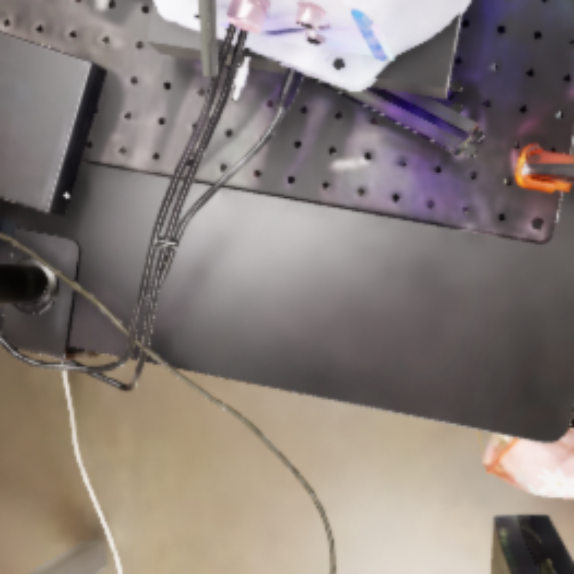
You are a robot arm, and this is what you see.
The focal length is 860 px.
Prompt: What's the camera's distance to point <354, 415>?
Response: 1700 millimetres

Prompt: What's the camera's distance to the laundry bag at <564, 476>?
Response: 1364 millimetres

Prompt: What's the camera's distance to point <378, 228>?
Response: 634 millimetres

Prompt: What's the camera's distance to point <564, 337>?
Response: 607 millimetres

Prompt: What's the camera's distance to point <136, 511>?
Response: 1773 millimetres

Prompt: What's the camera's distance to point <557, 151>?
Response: 601 millimetres

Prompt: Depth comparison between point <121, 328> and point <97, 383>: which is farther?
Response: point <97, 383>

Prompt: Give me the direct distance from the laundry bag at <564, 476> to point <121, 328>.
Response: 964 millimetres

